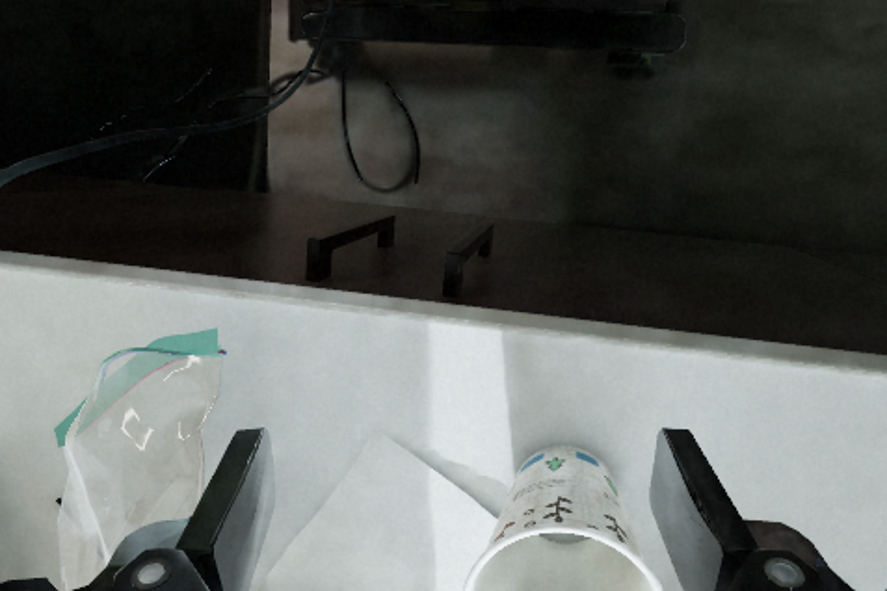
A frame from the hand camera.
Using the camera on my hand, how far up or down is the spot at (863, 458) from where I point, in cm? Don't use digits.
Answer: Down by thirteen centimetres.
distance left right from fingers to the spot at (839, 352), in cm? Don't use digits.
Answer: Right by twenty-three centimetres.
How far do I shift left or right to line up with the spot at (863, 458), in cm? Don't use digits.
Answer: Right by twenty-two centimetres.
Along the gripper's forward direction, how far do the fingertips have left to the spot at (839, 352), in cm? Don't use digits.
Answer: Twenty-one centimetres.
